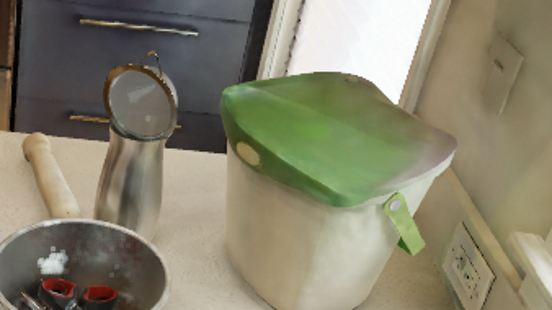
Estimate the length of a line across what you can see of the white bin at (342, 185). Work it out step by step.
True size ≈ 24.8 cm
Edge pixels: (225, 199), (424, 194)
Size in the image = √((424 - 225)² + (199 - 194)²) = 199 px
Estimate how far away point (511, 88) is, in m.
1.057
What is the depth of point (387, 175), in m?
0.910
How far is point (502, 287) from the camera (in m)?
0.997
